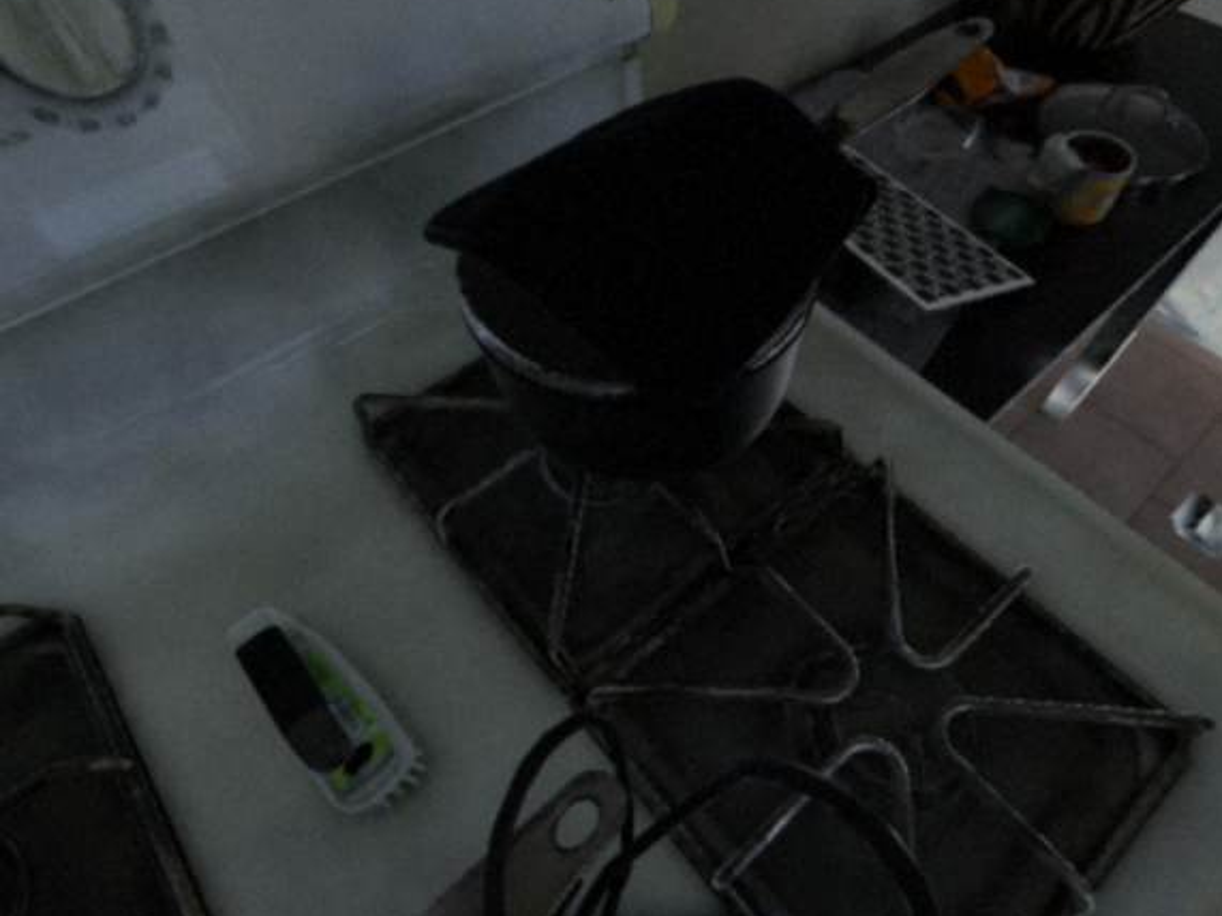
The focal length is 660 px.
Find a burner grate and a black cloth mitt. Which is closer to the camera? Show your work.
Burner grate: pixel (403, 403), depth ≈ 38.0 cm
Black cloth mitt: pixel (722, 230), depth ≈ 27.7 cm
Compare the depths: 27.7 < 38.0
Closer: black cloth mitt
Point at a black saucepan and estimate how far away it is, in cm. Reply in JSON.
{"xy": [628, 433], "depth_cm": 29.1}
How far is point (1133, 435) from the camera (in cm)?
151.5
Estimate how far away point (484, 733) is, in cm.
32.5
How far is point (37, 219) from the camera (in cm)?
27.1
